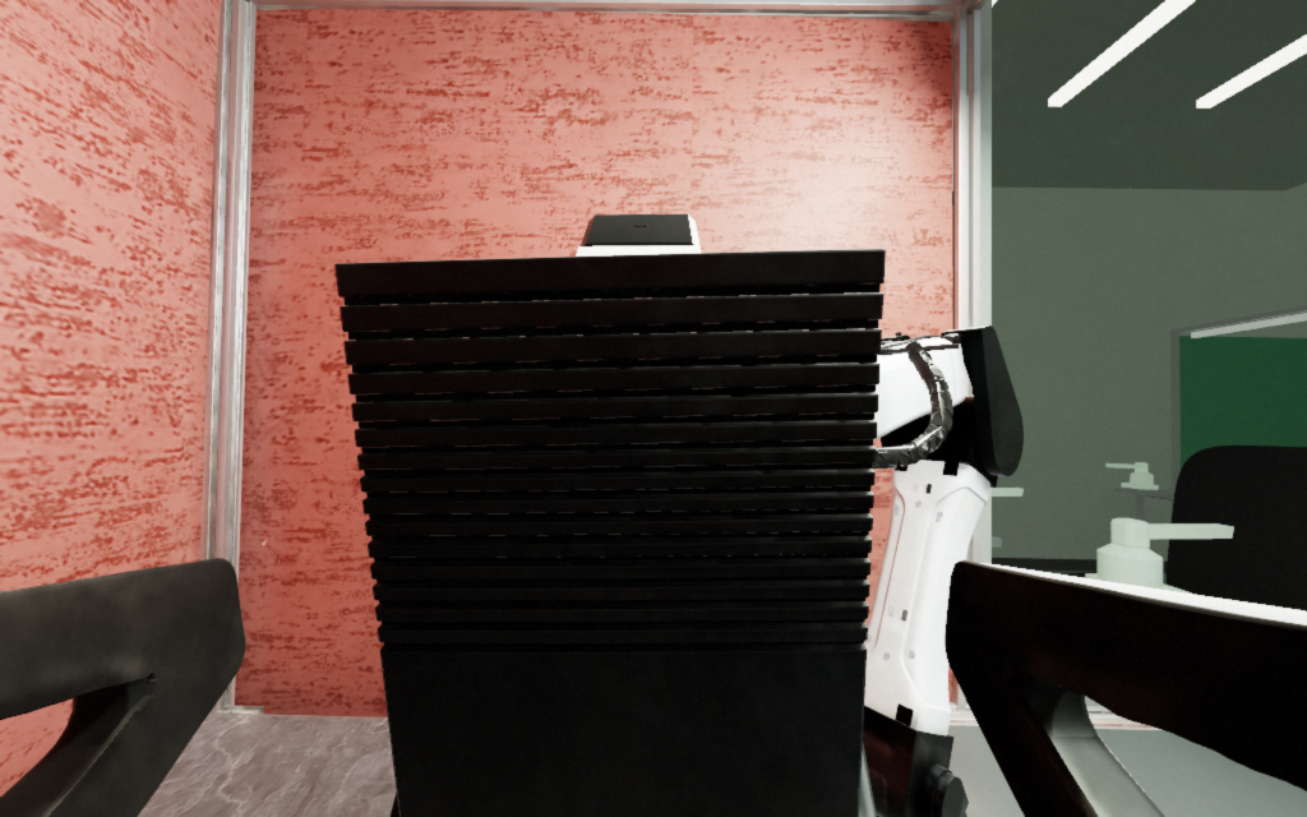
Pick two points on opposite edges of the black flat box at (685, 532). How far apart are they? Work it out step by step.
True size ≈ 6.7 cm
Edges: (366, 532), (869, 532)
Size in pixels = 869 − 366 = 503 px
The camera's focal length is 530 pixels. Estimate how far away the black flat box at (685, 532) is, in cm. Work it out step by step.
Depth = focal length × true size / size in pixels = 530 × 6.7 / 503 = 7.1 cm
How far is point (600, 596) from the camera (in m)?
0.07
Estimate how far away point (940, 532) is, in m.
0.40
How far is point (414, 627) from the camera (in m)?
0.07
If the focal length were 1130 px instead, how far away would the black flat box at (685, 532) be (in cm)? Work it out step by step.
Depth = focal length × true size / size in pixels = 1130 × 6.7 / 503 = 15.1 cm
